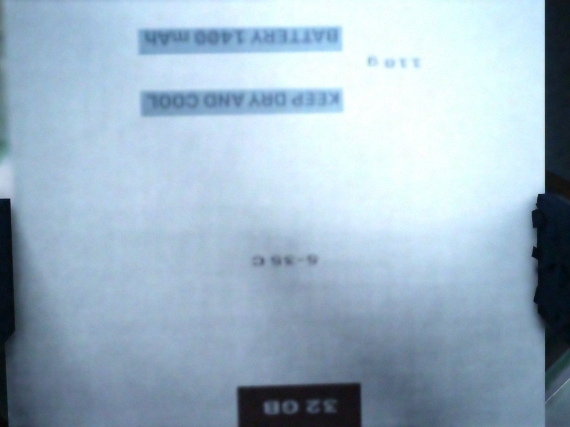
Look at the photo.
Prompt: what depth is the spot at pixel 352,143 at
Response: About 79 mm.

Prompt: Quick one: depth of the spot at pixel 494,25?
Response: About 80 mm.

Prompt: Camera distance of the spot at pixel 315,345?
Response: About 80 mm.

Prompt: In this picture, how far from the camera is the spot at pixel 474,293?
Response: About 81 mm.

